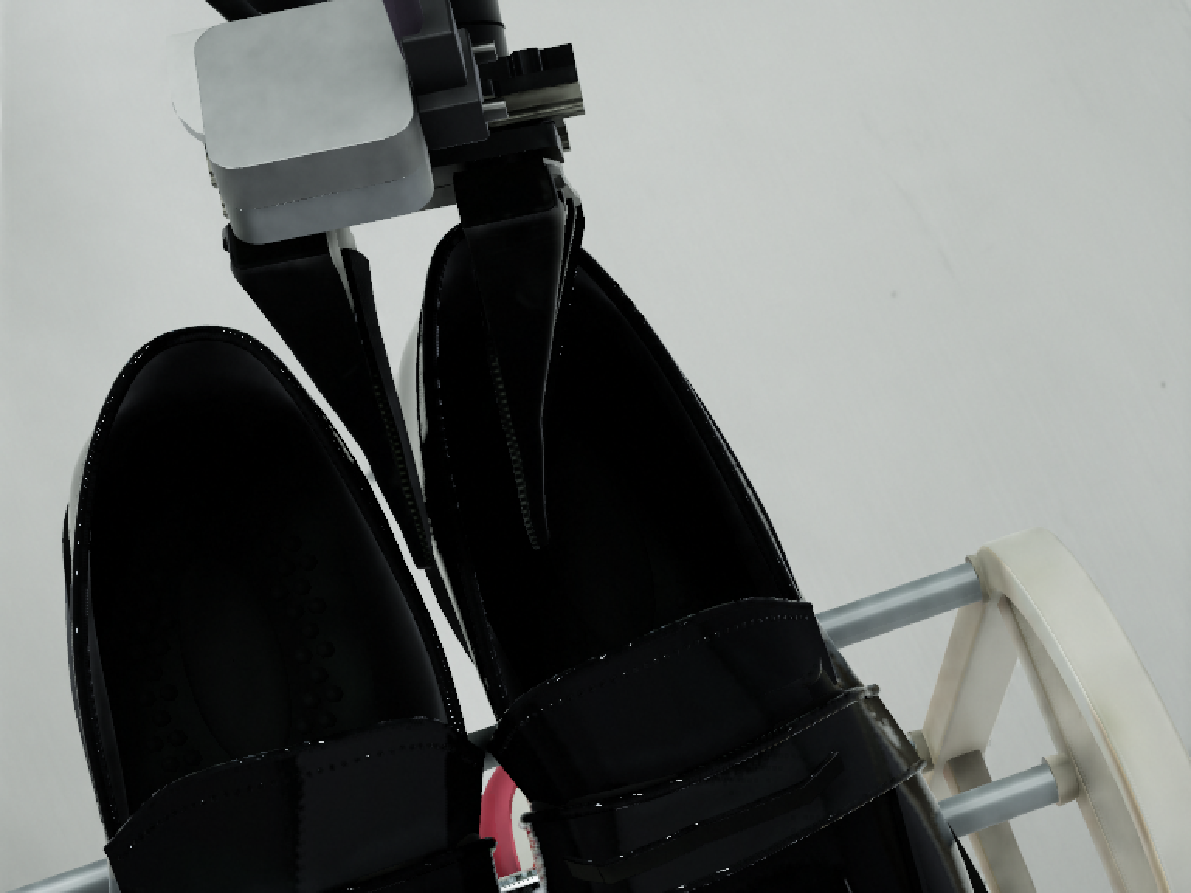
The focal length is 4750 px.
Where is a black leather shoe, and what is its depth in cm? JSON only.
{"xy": [241, 641], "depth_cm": 114.9}
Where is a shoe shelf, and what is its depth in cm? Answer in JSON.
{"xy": [1055, 610], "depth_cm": 111.9}
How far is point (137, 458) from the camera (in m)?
1.167
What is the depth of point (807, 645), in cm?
109.1
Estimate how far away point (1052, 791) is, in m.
1.152
